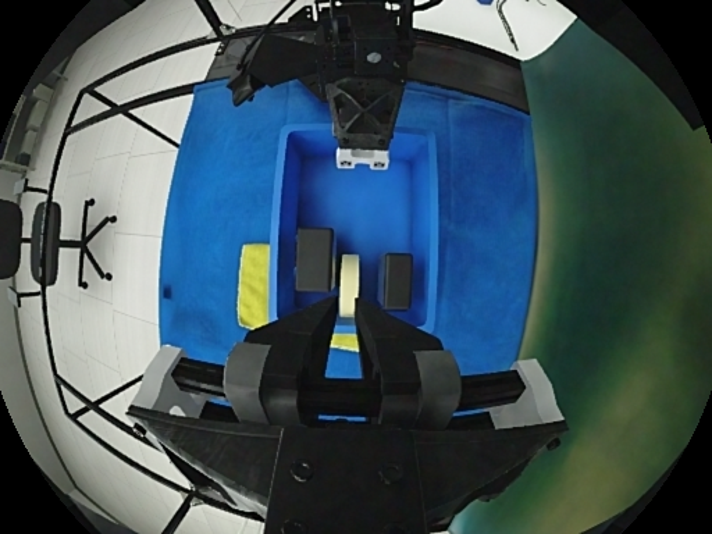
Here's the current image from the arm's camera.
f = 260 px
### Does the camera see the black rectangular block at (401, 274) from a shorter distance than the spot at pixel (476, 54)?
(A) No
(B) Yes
B

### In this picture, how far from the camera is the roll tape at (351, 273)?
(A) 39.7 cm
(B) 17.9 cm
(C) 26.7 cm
C

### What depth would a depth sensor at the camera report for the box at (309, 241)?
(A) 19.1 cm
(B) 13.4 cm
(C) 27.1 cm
C

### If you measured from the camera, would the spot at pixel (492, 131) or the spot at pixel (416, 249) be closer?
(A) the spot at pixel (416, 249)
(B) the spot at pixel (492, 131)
A

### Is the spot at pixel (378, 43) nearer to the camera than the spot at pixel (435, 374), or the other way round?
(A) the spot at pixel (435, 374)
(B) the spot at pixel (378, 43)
A

